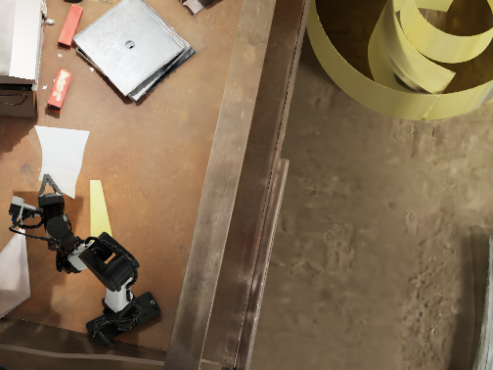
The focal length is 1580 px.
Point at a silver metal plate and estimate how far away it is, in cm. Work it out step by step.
Position in the image: (132, 73)
Edge pixels: (97, 68), (159, 19)
Size in pixels = √((159 − 97)² + (68 − 19)²) = 79 px
Physical size ≈ 23.6 cm
Depth = focal length × physical size ÷ size in pixels = 1580 × 23.6 ÷ 79 = 472.0 cm
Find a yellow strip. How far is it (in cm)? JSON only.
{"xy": [102, 223], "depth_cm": 434.3}
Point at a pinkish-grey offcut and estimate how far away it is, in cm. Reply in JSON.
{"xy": [10, 277], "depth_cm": 426.9}
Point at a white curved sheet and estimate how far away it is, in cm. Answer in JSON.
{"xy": [60, 151], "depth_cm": 423.4}
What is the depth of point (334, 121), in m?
5.268
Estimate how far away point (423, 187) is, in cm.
520.8
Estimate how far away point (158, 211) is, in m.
4.369
